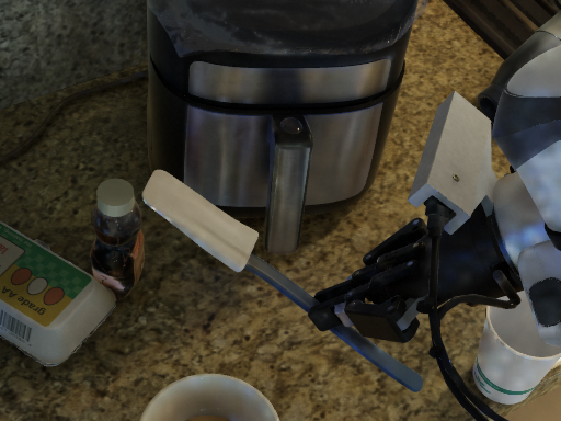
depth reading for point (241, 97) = 99.4 centimeters
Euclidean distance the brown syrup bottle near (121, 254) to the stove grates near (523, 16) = 68.6 centimeters
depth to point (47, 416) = 98.8 centimeters
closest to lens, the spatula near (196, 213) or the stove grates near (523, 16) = the spatula
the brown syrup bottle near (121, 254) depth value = 102.1 centimeters
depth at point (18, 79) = 122.0 centimeters
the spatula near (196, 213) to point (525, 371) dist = 37.3 centimeters
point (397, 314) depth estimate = 73.7 centimeters
